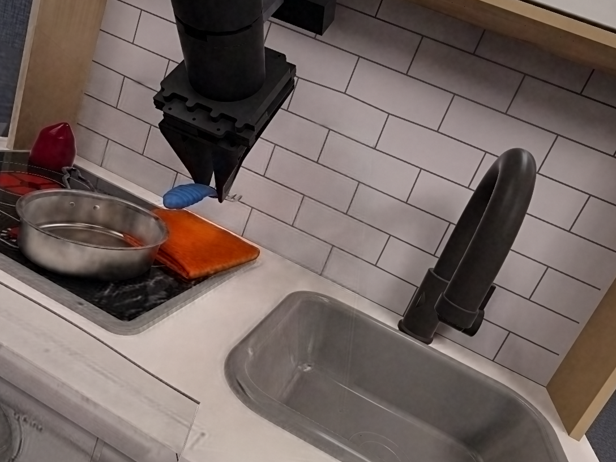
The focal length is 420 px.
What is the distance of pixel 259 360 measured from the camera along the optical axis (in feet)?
0.966

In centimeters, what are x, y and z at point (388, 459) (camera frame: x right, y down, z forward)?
(6.4, 18.1, 33.0)

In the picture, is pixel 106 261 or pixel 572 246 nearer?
pixel 106 261

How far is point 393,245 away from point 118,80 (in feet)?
1.195

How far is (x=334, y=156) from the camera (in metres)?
0.430

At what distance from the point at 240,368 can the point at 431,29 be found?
338 millimetres

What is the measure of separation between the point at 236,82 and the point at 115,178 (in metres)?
0.274

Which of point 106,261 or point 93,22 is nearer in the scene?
point 106,261

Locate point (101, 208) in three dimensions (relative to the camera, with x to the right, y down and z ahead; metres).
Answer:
(-0.169, -0.018, 0.348)

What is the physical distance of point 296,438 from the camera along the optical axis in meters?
0.227

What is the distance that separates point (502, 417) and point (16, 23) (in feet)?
2.266

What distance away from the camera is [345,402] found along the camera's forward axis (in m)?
0.375

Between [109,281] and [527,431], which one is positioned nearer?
[109,281]

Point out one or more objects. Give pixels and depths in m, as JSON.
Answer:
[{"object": "silver saucepan", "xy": [67, 236], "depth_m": 0.323}, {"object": "blue handled fork", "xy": [184, 191], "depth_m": 0.324}]

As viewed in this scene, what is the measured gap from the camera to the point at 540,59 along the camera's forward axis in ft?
1.183

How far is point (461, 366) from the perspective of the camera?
37.0cm

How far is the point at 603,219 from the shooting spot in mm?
367

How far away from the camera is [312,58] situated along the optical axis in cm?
41.9
